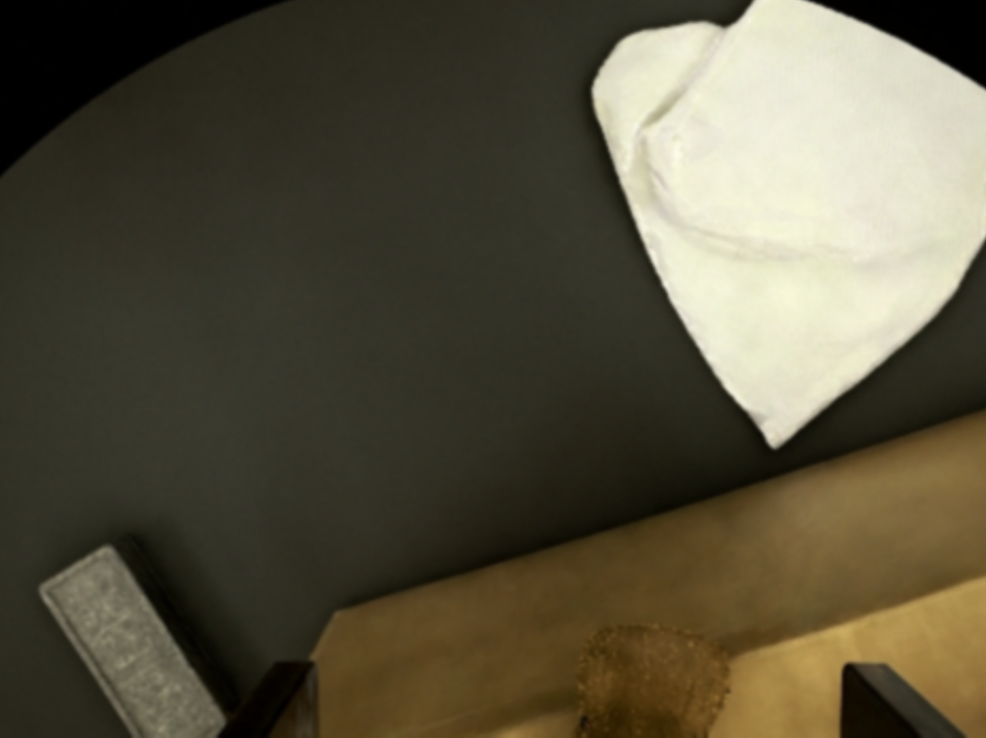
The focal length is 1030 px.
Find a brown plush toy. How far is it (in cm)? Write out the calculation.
Location: (668, 669)
Opposite edges: (577, 680), (731, 680)
Apparent span = 731 - 577 = 154 px
Physical span: about 4.9 cm
Depth = focal length * physical span / apparent span = 1030 * 4.9 / 154 = 32.8 cm
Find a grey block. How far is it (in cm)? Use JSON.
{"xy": [117, 584], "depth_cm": 57.4}
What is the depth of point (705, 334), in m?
0.602
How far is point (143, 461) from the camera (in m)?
0.604
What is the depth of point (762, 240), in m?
0.581
